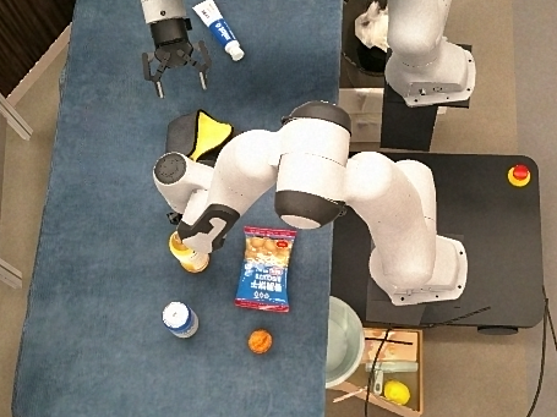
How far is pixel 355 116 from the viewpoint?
2.681m

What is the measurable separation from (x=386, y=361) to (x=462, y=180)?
62.0 centimetres

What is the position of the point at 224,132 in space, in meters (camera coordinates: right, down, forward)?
(-0.131, -0.184, 2.122)

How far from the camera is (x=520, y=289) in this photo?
8.365 feet

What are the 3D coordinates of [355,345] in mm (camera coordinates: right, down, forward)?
(209, 370, 2376)

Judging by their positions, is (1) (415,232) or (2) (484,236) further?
(2) (484,236)

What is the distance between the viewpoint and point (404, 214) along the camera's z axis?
153.3cm

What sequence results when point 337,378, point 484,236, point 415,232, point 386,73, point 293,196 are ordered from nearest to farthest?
point 293,196 → point 415,232 → point 386,73 → point 337,378 → point 484,236

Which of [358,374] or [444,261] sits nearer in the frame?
[444,261]

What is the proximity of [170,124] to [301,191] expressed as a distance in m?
0.828

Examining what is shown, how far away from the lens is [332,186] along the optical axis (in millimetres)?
1423

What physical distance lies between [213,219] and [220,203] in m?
0.051

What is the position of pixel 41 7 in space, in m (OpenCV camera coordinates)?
(-0.723, -0.611, 2.665)

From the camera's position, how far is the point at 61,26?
2.812 metres

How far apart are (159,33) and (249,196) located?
49.9cm

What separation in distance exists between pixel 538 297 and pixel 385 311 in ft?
1.959

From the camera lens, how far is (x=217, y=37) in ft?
7.317

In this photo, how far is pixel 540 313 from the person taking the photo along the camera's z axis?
8.278 ft

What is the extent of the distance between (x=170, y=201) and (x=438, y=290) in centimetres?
64.0

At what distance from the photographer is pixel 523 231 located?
8.534 ft

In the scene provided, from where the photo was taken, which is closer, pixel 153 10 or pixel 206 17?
pixel 153 10

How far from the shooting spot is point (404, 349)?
7.898ft

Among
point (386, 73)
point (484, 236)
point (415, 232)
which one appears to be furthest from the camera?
point (484, 236)
